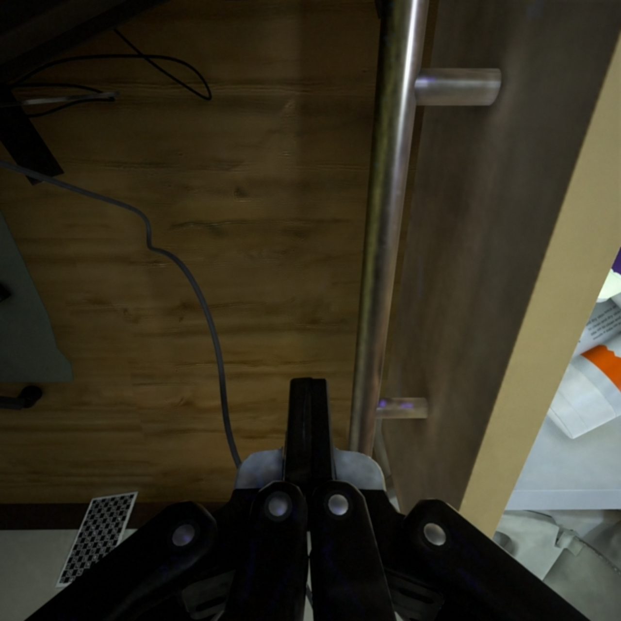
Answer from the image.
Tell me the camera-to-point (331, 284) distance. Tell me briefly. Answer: Maybe 95.3 cm.
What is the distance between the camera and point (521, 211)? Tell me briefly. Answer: 9.2 cm.
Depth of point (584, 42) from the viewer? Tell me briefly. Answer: 7.0 cm.
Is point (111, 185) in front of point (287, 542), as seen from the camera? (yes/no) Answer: No
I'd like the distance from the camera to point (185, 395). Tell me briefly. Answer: 113.7 cm or so.
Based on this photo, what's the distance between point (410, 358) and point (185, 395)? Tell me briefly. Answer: I get 107.6 cm.
